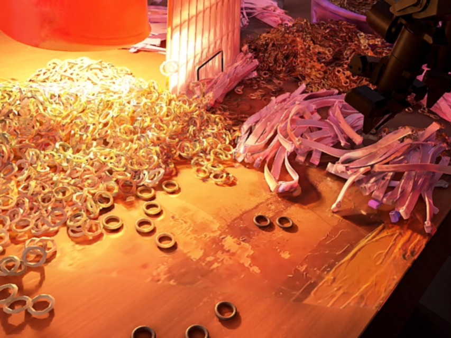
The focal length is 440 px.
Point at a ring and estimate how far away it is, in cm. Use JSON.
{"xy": [219, 303], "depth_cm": 56.7}
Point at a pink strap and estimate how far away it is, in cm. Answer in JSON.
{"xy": [245, 150], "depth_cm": 83.2}
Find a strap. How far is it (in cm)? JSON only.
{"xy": [351, 133], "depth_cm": 95.1}
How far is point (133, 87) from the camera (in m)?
0.833
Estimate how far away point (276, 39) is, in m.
1.267
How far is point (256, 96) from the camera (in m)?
1.086
